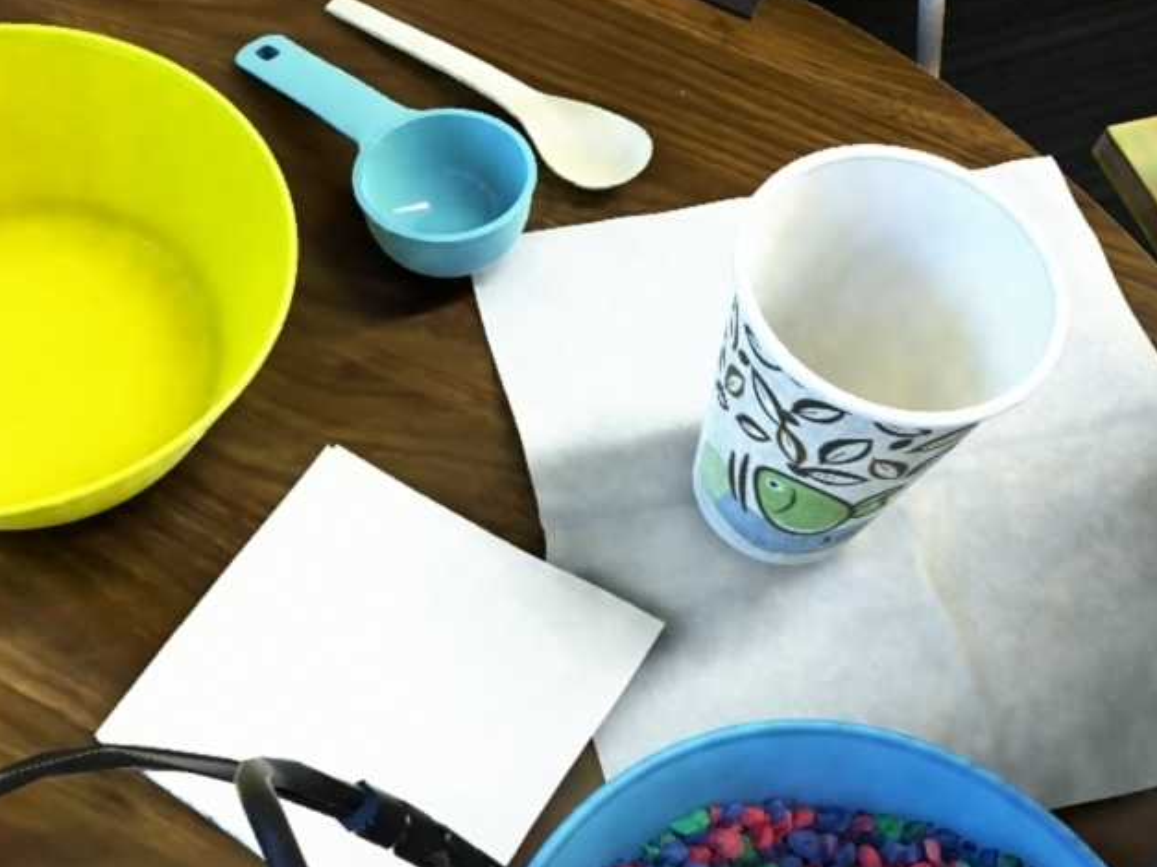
### How wide does the hand have to open to take the paper cup @ (820,414), in millimetres? Say it as you would aloud.
one hundred thirteen millimetres

### What's the range from the camera to the blue bowl @ (936,783), in millimetres? Say it as you would aloud.
three hundred forty-three millimetres

### Please estimate how far the teal scoop @ (467,176) lies from the yellow bowl @ (2,327). Give it in millimetres. Say it as you would aloud.
one hundred sixty-nine millimetres

### Judging from the image, how far is the paper cup @ (820,414) from the blue bowl @ (936,783), in millimetres? Say it as you would aloud.
one hundred millimetres

